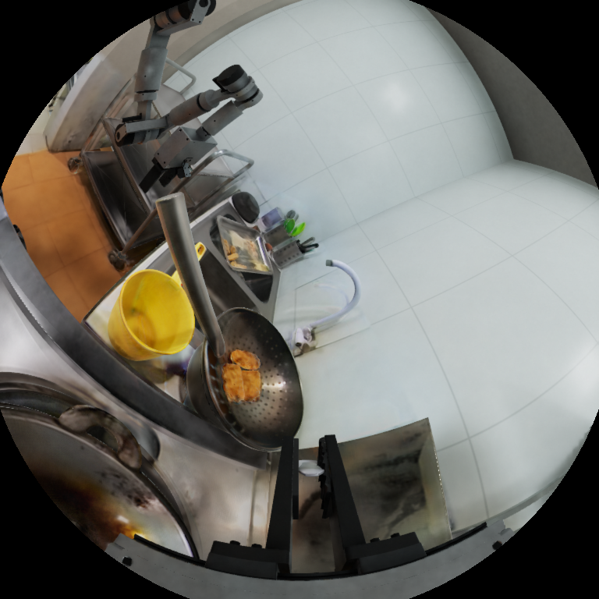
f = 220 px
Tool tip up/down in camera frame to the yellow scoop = up
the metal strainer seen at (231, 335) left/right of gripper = left
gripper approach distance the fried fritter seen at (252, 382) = 13 in
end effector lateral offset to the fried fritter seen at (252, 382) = 4 in to the left
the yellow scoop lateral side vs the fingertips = left
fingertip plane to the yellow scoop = 11 in
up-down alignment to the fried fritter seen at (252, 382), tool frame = 4 in down
